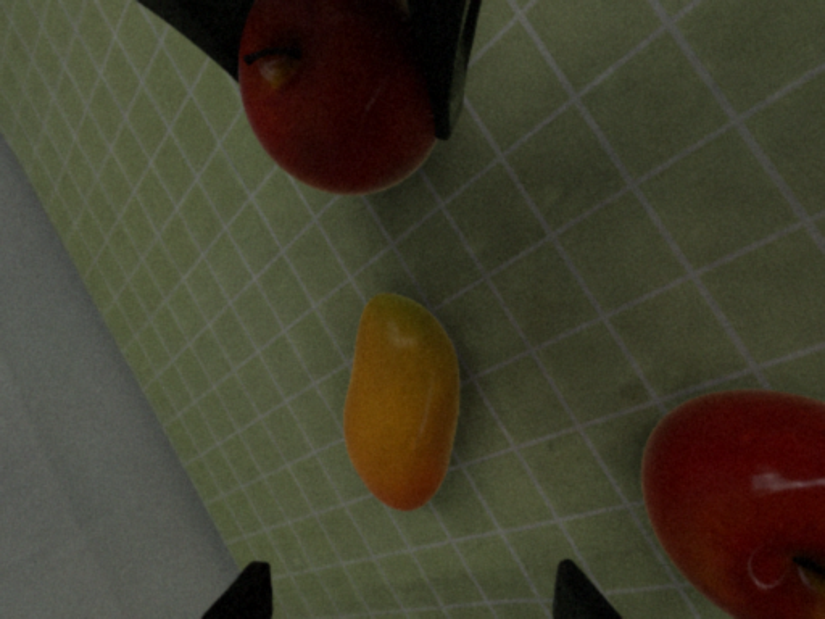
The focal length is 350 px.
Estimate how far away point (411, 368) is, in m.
0.166
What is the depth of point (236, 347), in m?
0.300
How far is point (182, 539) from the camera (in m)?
0.350
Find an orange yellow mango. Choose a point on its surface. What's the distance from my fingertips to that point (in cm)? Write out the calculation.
Where the fingertips would meet: pixel (411, 583), depth ≈ 11.5 cm
Orange yellow mango: pixel (422, 361), depth ≈ 16.7 cm
Forward = object depth - fingertip depth = 16.7 - 11.5 = 5.2 cm
Right of the fingertips ≈ 0.5 cm
Down from the fingertips ≈ -6.5 cm
Total distance = √(forward² + right² + down²) = √(5.2² + 0.5² + (-6.5)²) = 8.3 cm
